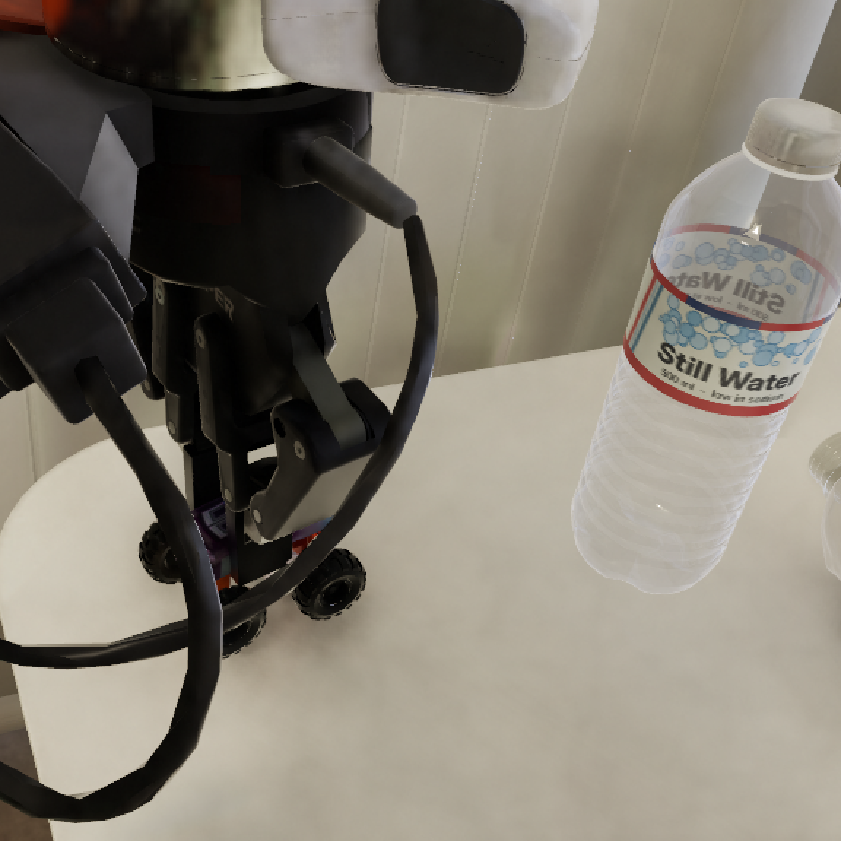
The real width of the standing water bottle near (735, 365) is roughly 6 centimeters.
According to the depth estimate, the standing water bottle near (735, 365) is 37 centimeters from the camera.
